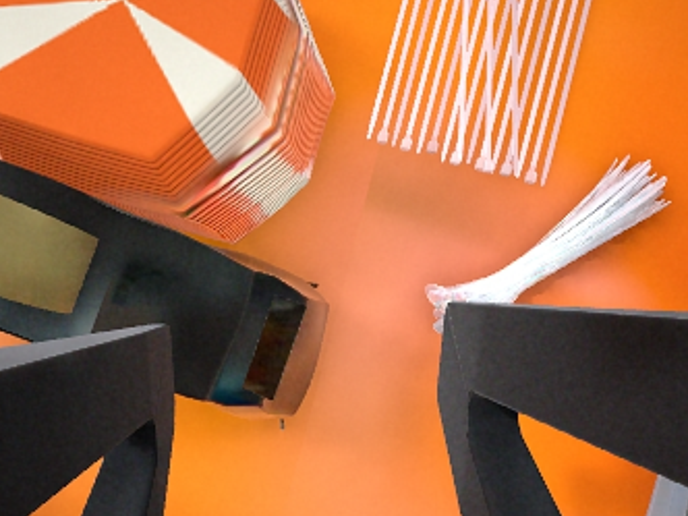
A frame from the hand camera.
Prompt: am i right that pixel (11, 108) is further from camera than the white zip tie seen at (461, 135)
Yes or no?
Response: no

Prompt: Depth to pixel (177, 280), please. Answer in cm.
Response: roughly 24.6 centimeters

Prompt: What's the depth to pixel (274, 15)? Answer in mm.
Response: roughly 229 millimeters

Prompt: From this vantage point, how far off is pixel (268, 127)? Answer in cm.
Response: roughly 24.2 centimeters

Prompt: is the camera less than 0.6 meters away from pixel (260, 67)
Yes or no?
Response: yes

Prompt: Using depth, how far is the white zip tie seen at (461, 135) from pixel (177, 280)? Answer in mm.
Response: roughly 132 millimeters

